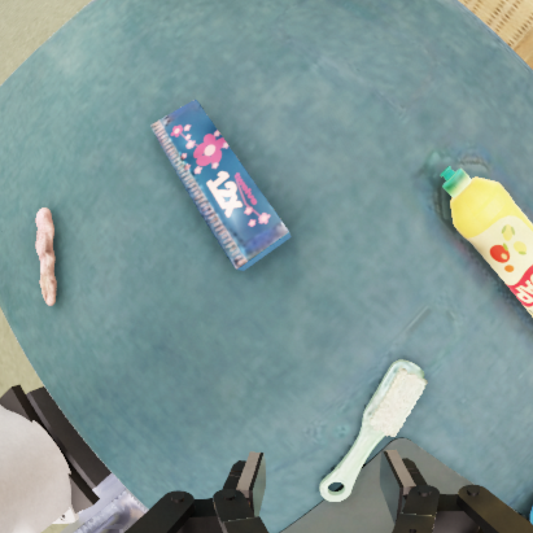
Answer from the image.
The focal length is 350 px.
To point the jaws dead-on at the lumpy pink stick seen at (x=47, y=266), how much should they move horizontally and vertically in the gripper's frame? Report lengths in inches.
11.2 in to the left / 3.8 in up
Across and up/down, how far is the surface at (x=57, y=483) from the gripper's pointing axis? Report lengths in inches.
11.5 in to the left / 6.1 in down
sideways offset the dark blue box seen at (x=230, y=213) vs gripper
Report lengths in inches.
2.9 in to the left
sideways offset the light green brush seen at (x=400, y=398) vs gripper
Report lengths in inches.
2.9 in to the right
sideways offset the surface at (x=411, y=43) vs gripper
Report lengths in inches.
4.4 in to the right
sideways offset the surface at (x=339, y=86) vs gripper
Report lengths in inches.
0.9 in to the right
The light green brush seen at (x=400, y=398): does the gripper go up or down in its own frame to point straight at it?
down
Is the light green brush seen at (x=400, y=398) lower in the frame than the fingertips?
no
